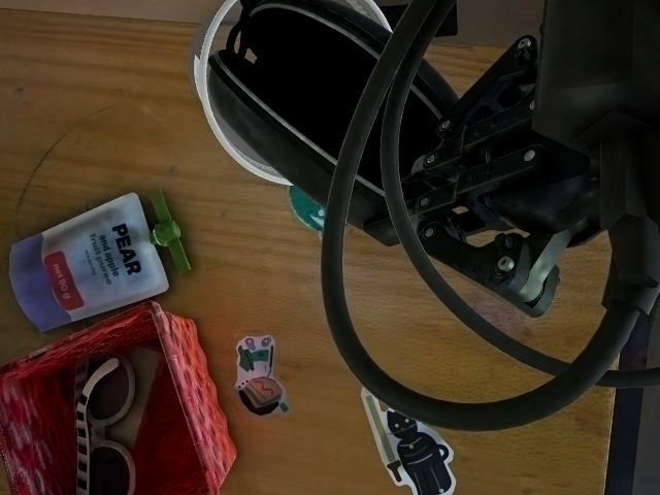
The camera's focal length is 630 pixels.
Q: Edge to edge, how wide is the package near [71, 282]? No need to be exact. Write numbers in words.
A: three inches
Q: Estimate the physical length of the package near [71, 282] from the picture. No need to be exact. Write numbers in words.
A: five inches
